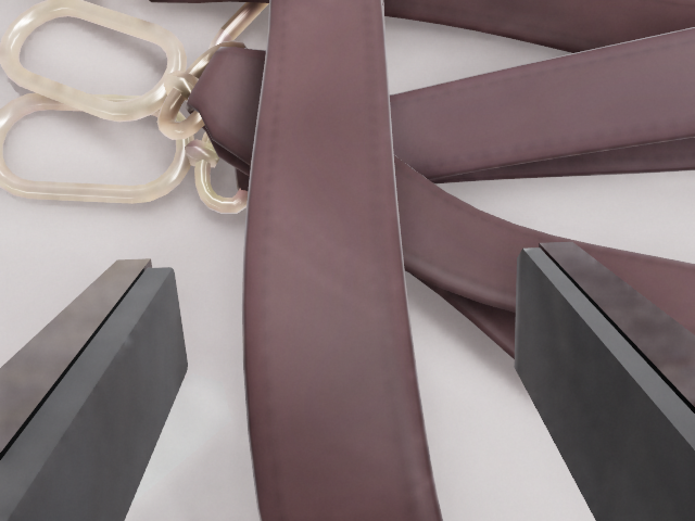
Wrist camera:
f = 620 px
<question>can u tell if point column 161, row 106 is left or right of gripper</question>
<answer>left</answer>
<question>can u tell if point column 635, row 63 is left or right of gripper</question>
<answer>right</answer>
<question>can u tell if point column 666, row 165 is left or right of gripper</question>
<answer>right</answer>
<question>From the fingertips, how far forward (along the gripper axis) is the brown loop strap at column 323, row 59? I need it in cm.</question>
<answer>approx. 3.3 centimetres</answer>
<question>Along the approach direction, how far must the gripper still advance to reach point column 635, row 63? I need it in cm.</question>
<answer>approx. 4.8 centimetres</answer>
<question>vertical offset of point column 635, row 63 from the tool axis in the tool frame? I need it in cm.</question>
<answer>up 2.7 centimetres</answer>
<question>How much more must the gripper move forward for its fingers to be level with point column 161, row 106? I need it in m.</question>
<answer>approx. 0.057 metres</answer>
